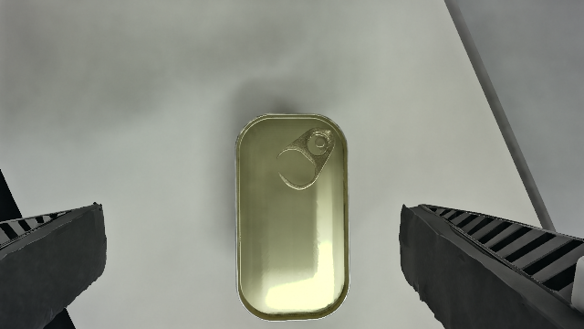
the point at (82, 62) horizontal side vs hand ... left
L/R of the point at (116, 197) w.r.t. gripper ... left
wrist-cam gripper alignment to the point at (555, 23) ... 14 cm right, then 8 cm up
fingertip advance needed to reach the point at (116, 197) ... 10 cm
fingertips to the rectangular tin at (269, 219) ... 6 cm
